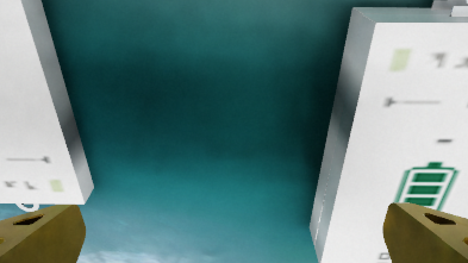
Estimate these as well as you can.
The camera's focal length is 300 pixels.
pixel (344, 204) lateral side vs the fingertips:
right
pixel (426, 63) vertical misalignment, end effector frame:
up by 3.7 centimetres
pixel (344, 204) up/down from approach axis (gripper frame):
down by 3.3 centimetres
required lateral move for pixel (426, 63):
right
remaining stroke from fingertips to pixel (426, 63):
3.7 centimetres
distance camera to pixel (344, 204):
14.2 centimetres
